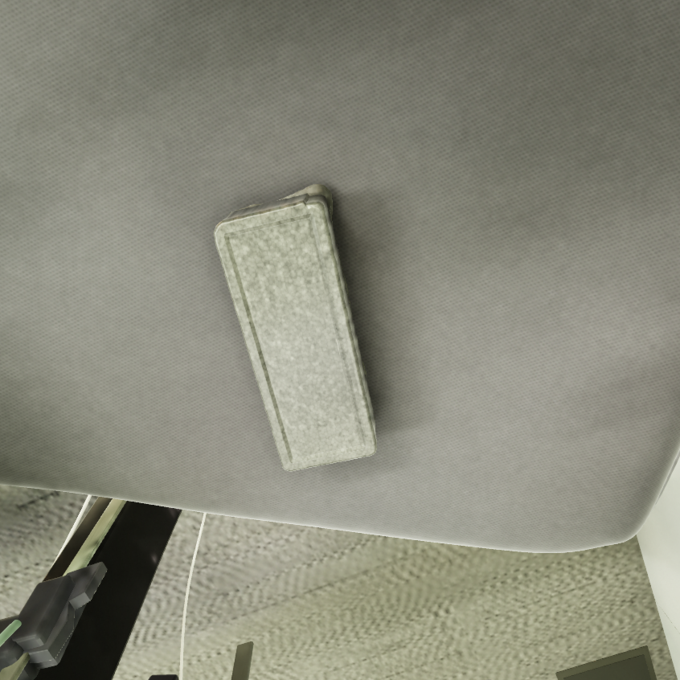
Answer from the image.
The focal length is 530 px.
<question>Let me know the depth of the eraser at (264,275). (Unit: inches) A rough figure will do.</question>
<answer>Around 9 in.</answer>
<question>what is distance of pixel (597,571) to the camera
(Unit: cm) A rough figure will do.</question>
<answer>Around 128 cm.</answer>
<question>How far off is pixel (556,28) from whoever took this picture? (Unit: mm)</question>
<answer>Around 227 mm.</answer>
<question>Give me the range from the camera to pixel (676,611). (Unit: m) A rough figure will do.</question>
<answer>Around 1.17 m.</answer>
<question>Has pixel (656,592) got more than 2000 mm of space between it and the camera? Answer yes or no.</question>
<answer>No.</answer>
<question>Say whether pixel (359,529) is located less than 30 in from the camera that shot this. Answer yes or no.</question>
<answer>Yes.</answer>
